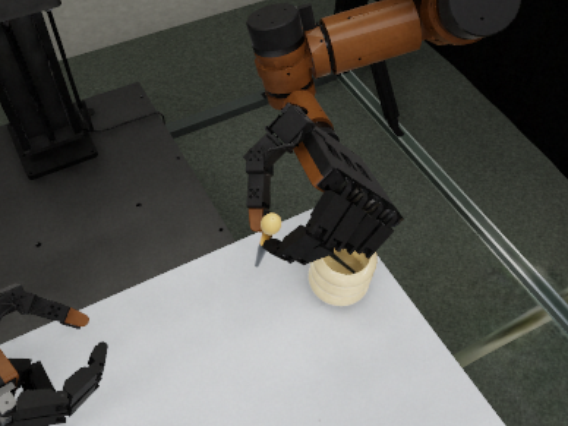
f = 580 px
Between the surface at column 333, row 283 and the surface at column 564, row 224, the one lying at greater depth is the surface at column 564, row 224.
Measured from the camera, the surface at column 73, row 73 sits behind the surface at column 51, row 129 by 2.7ft.
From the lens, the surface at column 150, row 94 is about 7.0ft away.
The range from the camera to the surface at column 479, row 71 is 7.1ft.
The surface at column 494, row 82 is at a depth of 7.0ft.
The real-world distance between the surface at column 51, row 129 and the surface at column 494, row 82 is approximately 5.1ft.
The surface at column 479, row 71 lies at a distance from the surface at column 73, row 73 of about 5.0ft.
